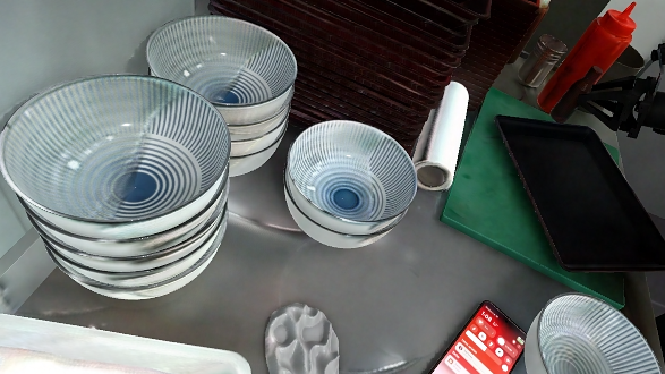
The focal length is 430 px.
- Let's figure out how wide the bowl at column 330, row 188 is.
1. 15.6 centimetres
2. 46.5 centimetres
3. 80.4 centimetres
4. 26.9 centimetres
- 1
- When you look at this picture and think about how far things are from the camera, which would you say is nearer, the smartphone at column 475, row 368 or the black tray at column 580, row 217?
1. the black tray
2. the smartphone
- 2
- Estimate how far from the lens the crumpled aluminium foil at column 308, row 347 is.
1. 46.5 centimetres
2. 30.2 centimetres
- 1
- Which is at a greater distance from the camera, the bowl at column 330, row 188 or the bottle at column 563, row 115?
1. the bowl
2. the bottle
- 2
